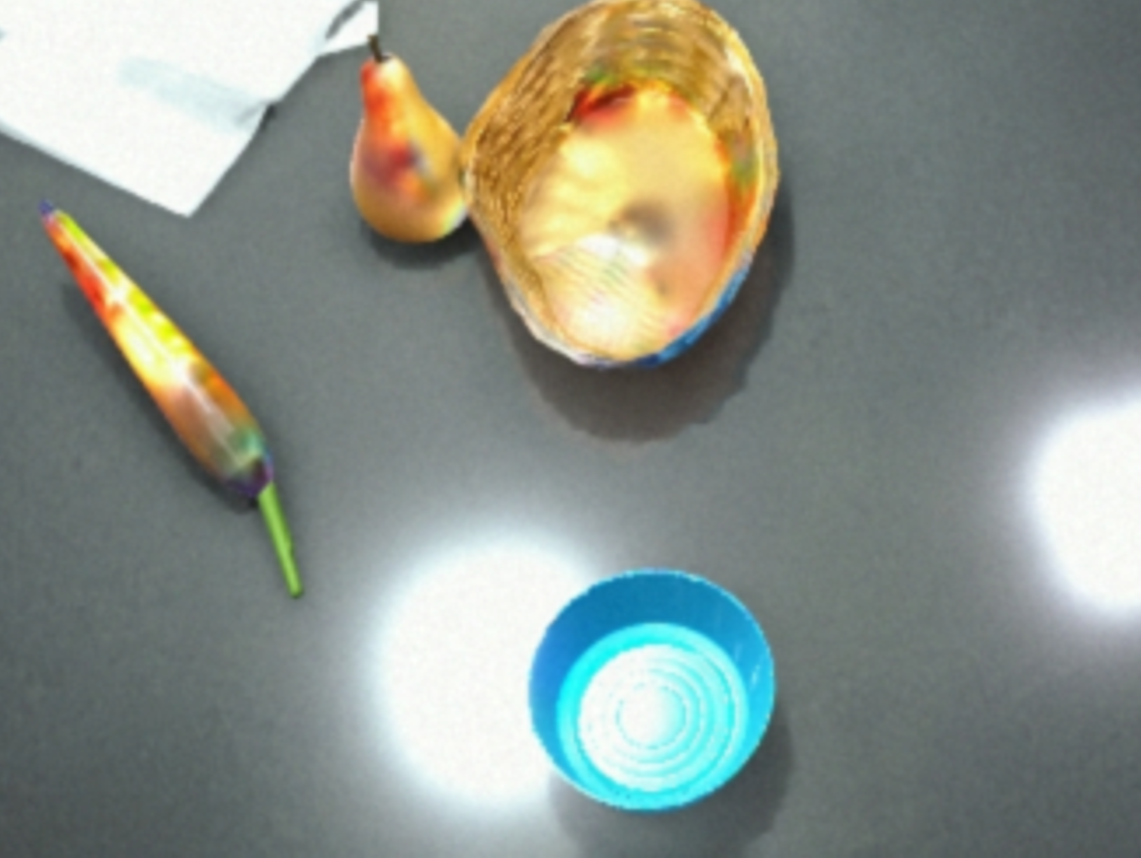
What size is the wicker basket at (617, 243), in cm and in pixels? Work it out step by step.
Actual span ≈ 17.1 cm
Edge pixels: (486, 252), (765, 112)
Span in the image = √((765 - 486)² + (252 - 112)²) = 312 px
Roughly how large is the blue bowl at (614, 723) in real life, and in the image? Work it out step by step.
Actual span ≈ 11.7 cm
Edge pixels: (525, 691), (772, 691)
Span in the image = 772 - 525 = 247 px
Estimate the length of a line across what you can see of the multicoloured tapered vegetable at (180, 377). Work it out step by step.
Actual span ≈ 20.2 cm
Edge pixels: (65, 213), (290, 532)
Span in the image = √((290 - 65)² + (532 - 213)²) = 390 px
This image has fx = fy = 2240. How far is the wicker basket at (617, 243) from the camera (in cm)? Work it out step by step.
Distance from the camera = focal length × actual span / span in the image = 2240 × 17.1 / 312 = 122.8 cm
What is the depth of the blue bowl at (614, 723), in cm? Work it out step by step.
Distance from the camera = focal length × actual span / span in the image = 2240 × 11.7 / 247 = 106.1 cm
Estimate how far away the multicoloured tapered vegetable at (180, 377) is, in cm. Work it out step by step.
Distance from the camera = focal length × actual span / span in the image = 2240 × 20.2 / 390 = 116.0 cm
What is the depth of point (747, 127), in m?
1.236
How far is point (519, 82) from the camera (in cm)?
122.2
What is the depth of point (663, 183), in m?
1.250
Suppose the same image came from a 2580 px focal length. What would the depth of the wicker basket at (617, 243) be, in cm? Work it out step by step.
Distance from the camera = focal length × actual span / span in the image = 2580 × 17.1 / 312 = 141.4 cm
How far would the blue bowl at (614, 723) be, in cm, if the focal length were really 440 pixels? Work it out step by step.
Distance from the camera = focal length × actual span / span in the image = 440 × 11.7 / 247 = 20.8 cm
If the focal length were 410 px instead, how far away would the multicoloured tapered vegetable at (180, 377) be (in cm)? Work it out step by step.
Distance from the camera = focal length × actual span / span in the image = 410 × 20.2 / 390 = 21.2 cm
